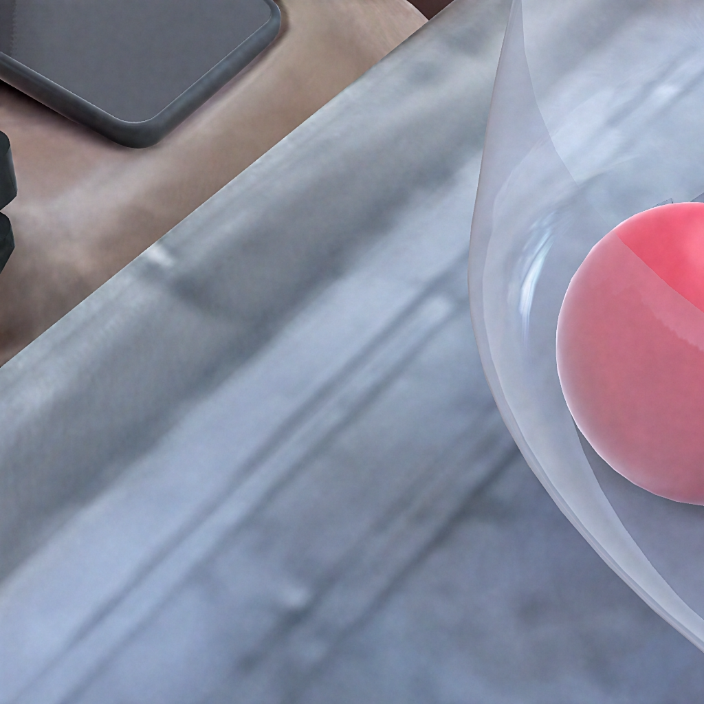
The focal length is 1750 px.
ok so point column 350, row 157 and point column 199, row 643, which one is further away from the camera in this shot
point column 350, row 157

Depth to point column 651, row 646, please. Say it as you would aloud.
three hundred sixteen millimetres

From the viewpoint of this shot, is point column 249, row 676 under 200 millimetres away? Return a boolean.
false

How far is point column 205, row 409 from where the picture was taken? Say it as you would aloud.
three hundred fifty-five millimetres

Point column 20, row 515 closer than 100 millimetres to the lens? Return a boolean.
false

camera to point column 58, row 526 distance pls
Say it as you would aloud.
three hundred thirty-four millimetres

